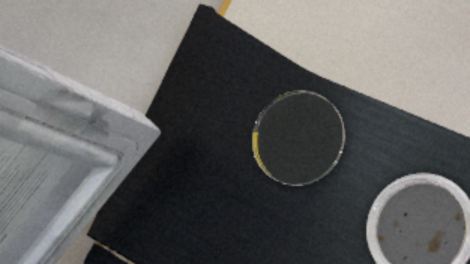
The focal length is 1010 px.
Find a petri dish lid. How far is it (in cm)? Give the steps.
Position in the image: (307, 129)
Edge pixels: (264, 172), (331, 105)
Size in pixels = √((331 − 264)² + (172 − 105)²) = 95 px
Actual size ≈ 9.1 cm
Distance = focal length × actual size / size in pixels = 1010 × 9.1 / 95 = 96.7 cm
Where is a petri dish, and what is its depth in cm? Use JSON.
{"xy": [427, 242], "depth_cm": 91.0}
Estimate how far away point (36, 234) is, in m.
0.91
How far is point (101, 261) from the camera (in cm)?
99.7
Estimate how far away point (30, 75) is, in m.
0.76
